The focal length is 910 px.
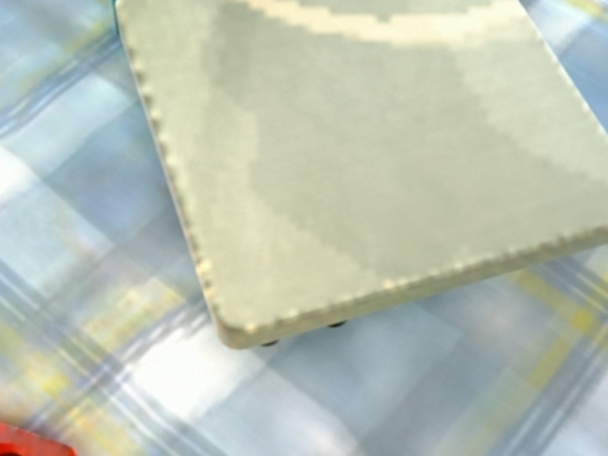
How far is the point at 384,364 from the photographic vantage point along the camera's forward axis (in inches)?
9.72

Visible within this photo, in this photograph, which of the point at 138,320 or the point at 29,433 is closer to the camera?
the point at 29,433

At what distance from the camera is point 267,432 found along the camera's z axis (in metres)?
0.235

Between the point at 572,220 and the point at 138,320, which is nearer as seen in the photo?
the point at 572,220

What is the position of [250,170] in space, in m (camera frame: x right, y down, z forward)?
(-0.013, -0.014, 0.219)

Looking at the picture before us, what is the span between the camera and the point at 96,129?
28.2 cm

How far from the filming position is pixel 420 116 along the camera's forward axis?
23.0cm

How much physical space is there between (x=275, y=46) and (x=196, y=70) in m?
0.023

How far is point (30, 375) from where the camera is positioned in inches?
9.36

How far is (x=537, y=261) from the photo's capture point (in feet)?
0.724

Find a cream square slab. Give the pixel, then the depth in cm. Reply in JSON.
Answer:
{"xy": [266, 126], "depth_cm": 22.6}

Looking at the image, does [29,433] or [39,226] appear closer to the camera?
[29,433]

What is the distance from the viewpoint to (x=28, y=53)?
0.296 meters

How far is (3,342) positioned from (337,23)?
0.125m

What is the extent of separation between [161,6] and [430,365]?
0.122 meters

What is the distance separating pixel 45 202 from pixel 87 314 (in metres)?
0.040

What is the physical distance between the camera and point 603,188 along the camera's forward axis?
222 mm

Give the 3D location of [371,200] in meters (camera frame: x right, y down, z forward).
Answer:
(0.016, -0.007, 0.216)
